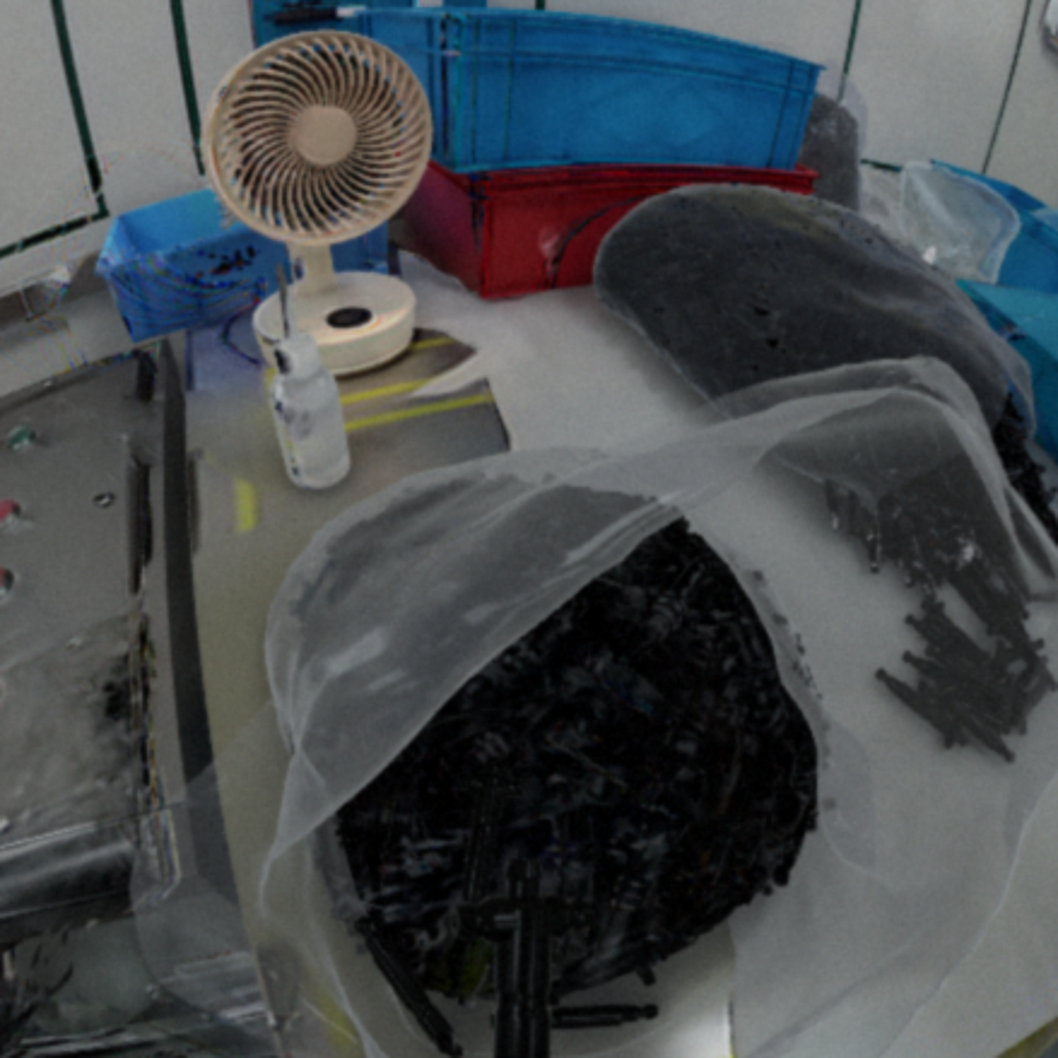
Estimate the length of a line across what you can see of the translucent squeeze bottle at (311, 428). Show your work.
Actual size: about 3.5 cm
Edge pixels: (277, 436), (344, 422)
Apparent size = sqrt((344 - 277)^2 + (436 - 422)^2) = 68 px
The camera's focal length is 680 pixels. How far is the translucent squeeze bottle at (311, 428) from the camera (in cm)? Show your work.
Distance from the camera = focal length * actual size / apparent size = 680 * 3.5 / 68 = 35.0 cm
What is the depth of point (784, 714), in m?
0.217
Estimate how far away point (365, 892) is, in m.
0.208
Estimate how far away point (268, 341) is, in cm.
40.6
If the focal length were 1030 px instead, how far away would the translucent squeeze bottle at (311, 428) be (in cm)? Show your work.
Distance from the camera = focal length * actual size / apparent size = 1030 * 3.5 / 68 = 53.0 cm
